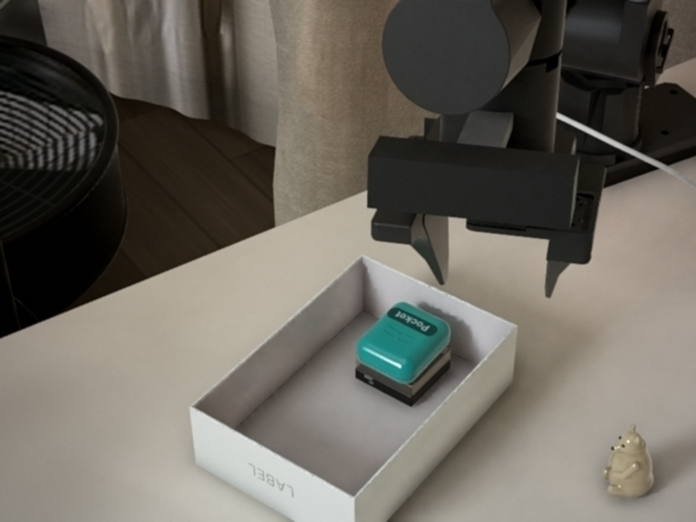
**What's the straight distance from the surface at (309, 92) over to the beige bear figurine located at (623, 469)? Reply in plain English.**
I'd say 50.7 centimeters.

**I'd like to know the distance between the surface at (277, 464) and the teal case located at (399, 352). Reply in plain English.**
10.9 centimeters or so.

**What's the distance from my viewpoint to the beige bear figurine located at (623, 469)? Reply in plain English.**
It's about 76.4 centimeters away.

